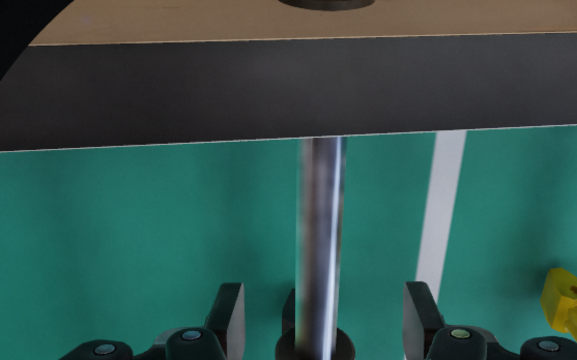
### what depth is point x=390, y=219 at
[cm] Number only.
30.2

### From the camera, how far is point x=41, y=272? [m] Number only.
0.297

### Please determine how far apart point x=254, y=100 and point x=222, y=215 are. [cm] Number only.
15.5

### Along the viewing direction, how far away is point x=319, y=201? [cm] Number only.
18.9

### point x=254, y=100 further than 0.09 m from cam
yes

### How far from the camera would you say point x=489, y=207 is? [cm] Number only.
30.5

